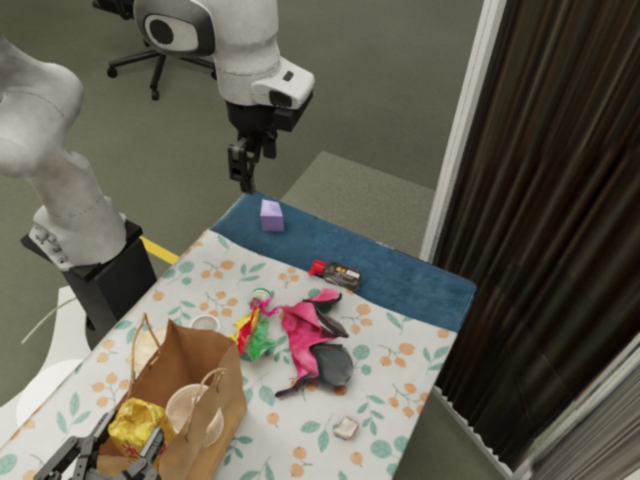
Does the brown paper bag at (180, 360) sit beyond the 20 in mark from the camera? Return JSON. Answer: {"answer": true}
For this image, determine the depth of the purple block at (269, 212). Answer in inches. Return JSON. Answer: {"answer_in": 46.6}
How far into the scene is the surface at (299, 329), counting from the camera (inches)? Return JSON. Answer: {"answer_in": 40.2}
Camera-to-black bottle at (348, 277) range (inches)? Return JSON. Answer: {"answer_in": 42.9}
